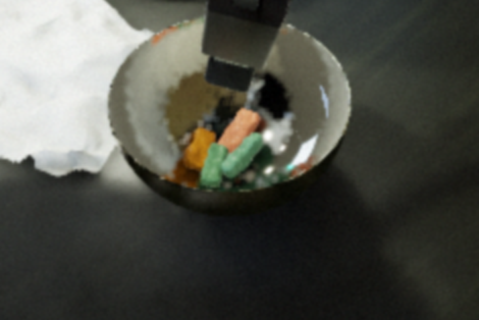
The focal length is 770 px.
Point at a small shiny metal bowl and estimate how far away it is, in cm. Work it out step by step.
Location: (310, 104)
Opposite edges: (108, 117), (350, 117)
Size in pixels = 350 - 108 = 242 px
Real size ≈ 12.5 cm
Depth = focal length × real size / size in pixels = 770 × 12.5 / 242 = 39.8 cm
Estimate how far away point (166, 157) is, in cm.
42.9
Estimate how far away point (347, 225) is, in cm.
40.0
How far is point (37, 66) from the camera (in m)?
0.488
